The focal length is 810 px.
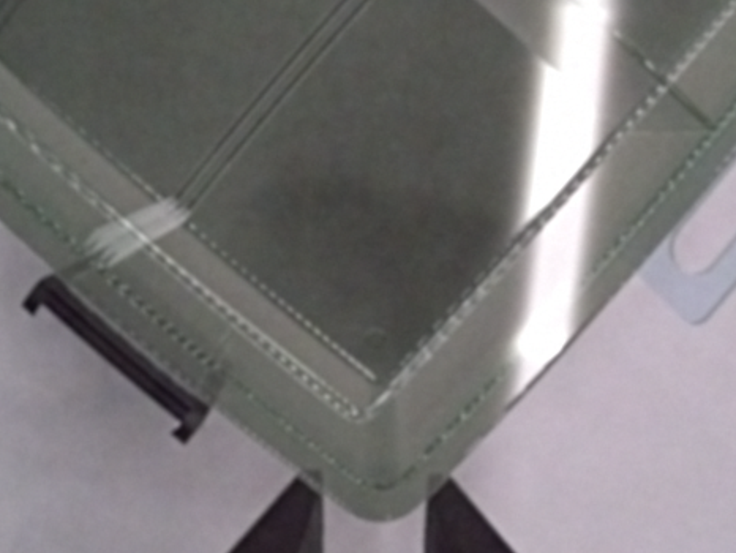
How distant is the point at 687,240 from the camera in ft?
0.455

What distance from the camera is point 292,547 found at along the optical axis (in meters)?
0.081

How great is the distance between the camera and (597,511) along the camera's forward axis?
0.149 meters

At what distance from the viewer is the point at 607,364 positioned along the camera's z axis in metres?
0.143

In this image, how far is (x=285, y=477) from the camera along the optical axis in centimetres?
14.7

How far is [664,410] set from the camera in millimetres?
145

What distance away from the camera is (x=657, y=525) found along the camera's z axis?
149mm

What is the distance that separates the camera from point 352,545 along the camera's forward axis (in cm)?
15.0

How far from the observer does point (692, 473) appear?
14.7 centimetres

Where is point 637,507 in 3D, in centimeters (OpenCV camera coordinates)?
(5.2, 4.6, 14.9)
